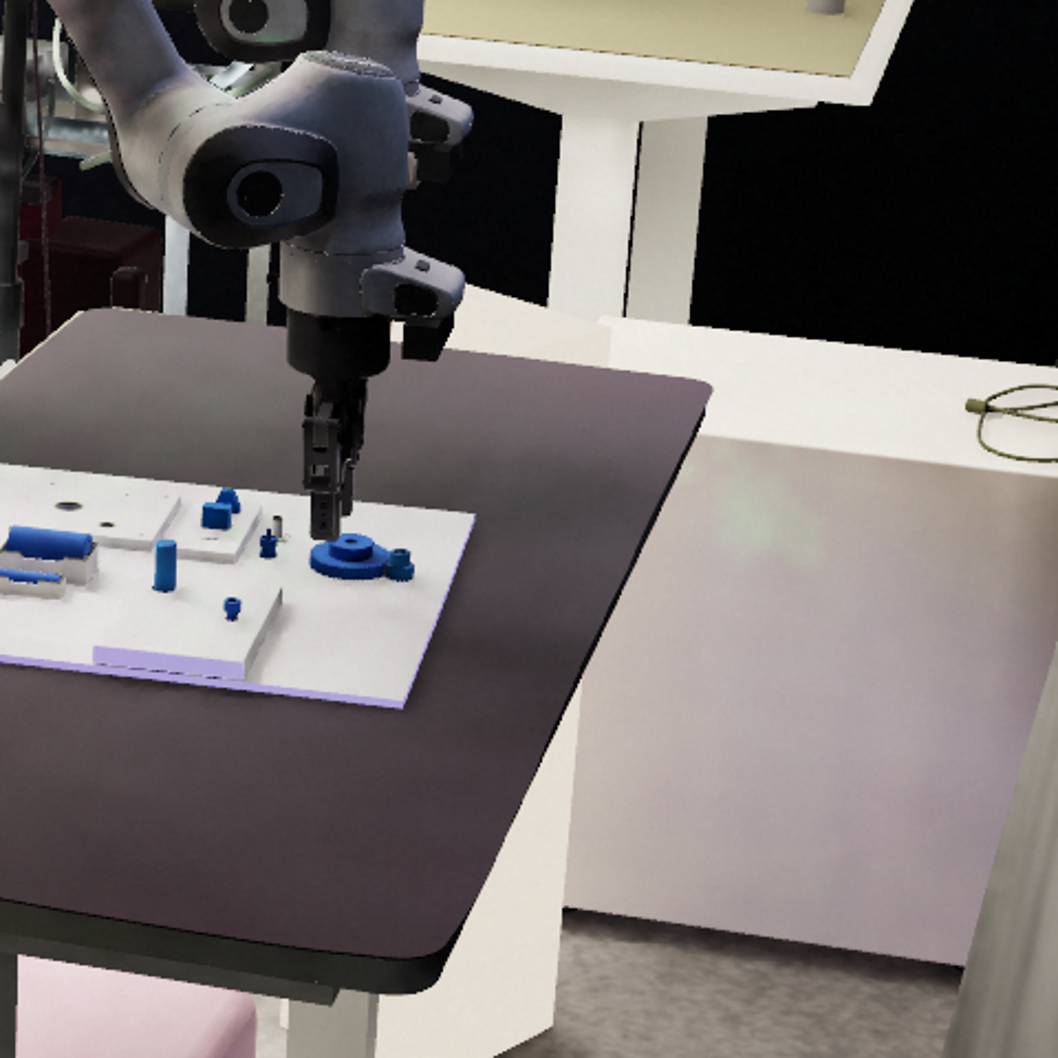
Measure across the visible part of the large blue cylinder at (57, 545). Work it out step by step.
Real size ≈ 6.1 cm
Edges: (7, 539), (90, 549)
Size in pixels = √((90 − 7)² + (549 − 539)²) = 84 px
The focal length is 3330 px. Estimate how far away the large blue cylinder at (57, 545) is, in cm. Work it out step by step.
Distance = focal length × real size ÷ size in pixels = 3330 × 6.1 ÷ 84 = 241.8 cm
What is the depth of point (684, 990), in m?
3.689
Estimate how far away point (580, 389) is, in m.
2.952
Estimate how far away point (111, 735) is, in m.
2.189
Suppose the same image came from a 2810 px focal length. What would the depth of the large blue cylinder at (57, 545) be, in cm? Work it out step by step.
Distance = focal length × real size ÷ size in pixels = 2810 × 6.1 ÷ 84 = 204.1 cm
